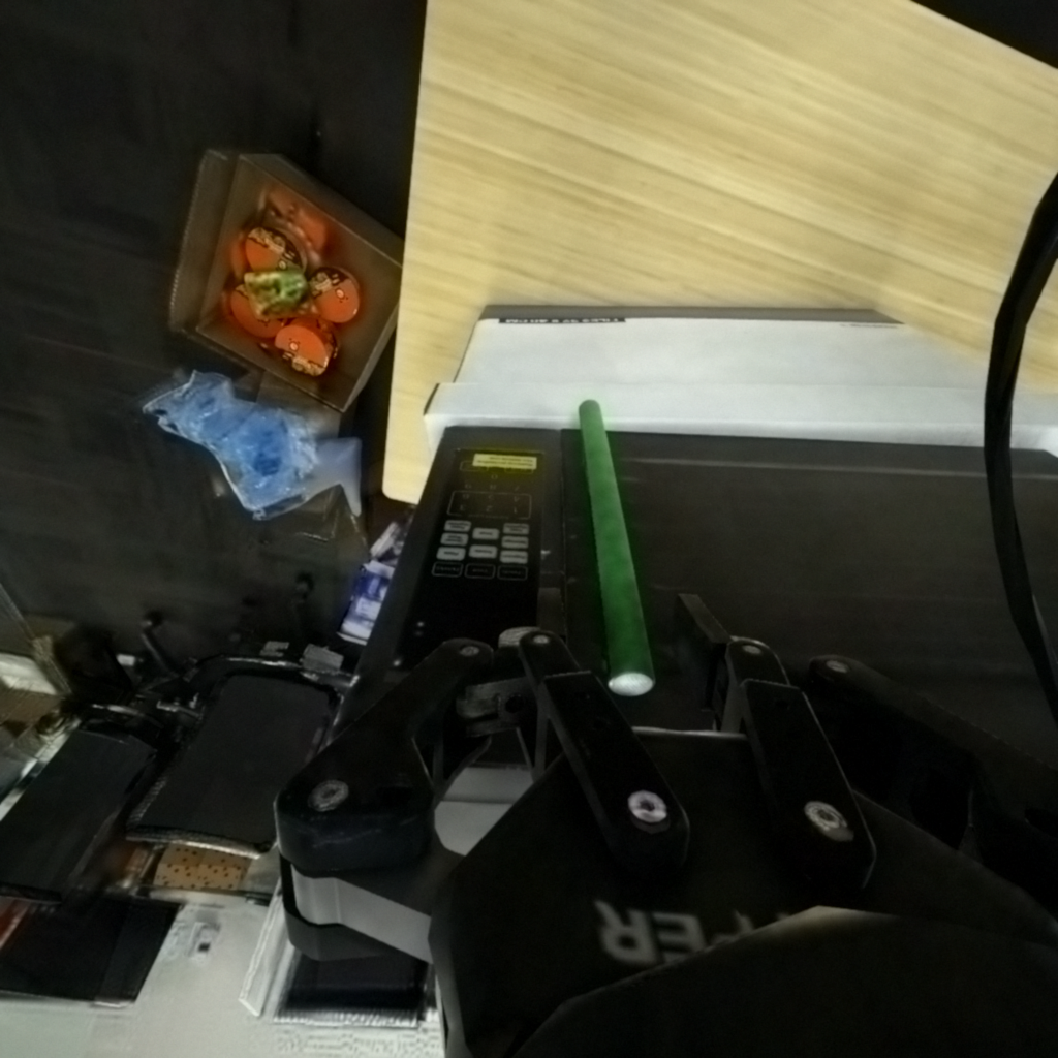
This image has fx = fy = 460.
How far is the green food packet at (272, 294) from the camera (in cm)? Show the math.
True span ≈ 17.2 cm
Edges: (248, 296), (310, 292)
Span in the image = √((310 - 248)² + (296 - 292)²) = 62 px
Depth = focal length · true span / span in the image = 460 · 17.2 / 62 = 127.6 cm
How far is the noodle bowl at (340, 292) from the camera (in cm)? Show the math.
True span ≈ 12.5 cm
Edges: (315, 300), (358, 284)
Span in the image = √((358 - 315)² + (300 - 284)²) = 46 px
Depth = focal length · true span / span in the image = 460 · 12.5 / 46 = 125.0 cm
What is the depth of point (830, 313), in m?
0.559
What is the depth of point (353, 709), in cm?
16.5
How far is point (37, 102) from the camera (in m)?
1.076
